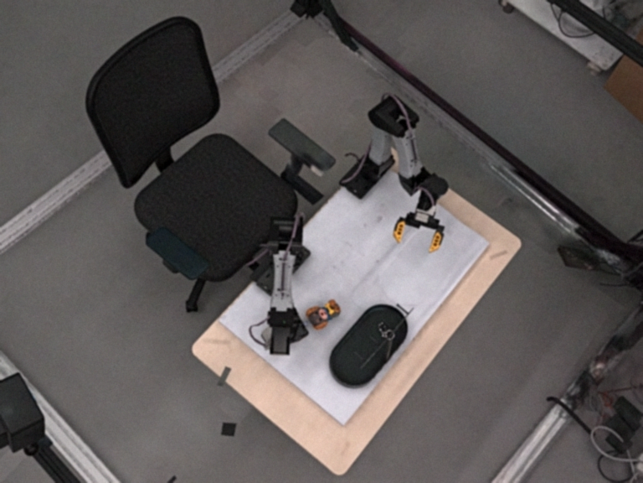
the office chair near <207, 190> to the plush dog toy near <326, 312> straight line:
2.4 feet.
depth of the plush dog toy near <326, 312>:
7.8 feet.
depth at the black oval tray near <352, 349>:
7.8 feet.
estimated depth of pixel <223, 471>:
9.3 feet.
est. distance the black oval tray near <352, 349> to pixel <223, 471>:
2.7 feet.
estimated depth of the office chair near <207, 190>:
9.2 feet.
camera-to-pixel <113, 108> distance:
8.0 feet.
